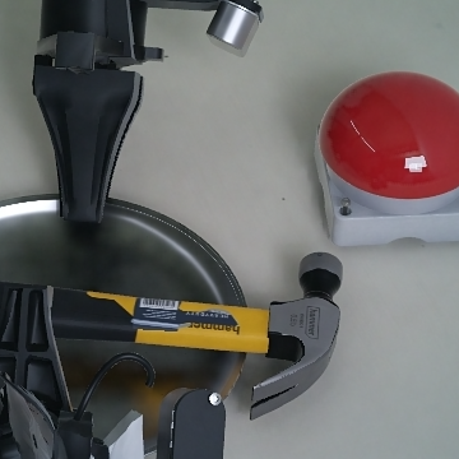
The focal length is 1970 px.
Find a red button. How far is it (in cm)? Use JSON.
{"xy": [381, 175], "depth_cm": 105.6}
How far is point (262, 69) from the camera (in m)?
1.201
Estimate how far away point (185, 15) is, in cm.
123.9
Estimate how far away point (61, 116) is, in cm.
106.6
